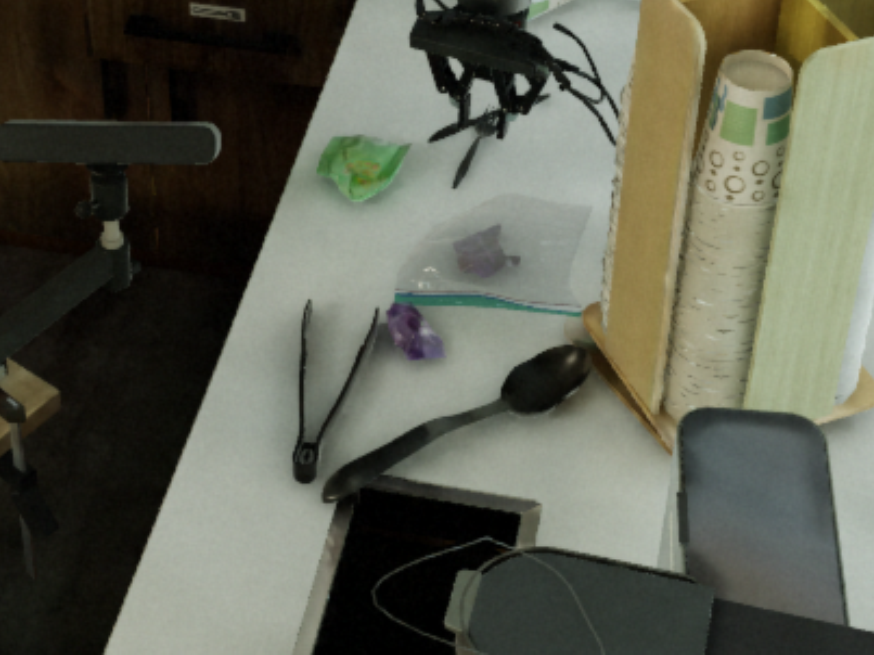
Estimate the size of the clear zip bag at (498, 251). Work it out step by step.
Physical size ≈ 16.4 cm
Edge pixels: (414, 245), (574, 257)
Size in the image = √((574 − 414)² + (257 − 245)²) = 160 px
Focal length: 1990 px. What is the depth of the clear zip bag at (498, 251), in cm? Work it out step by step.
Distance from the camera = focal length × physical size ÷ size in the image = 1990 × 16.4 ÷ 160 = 204.0 cm
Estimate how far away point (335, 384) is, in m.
1.939
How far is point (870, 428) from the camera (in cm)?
189.9
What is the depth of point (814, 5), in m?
1.632
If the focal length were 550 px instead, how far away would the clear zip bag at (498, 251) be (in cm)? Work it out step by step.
Distance from the camera = focal length × physical size ÷ size in the image = 550 × 16.4 ÷ 160 = 56.4 cm
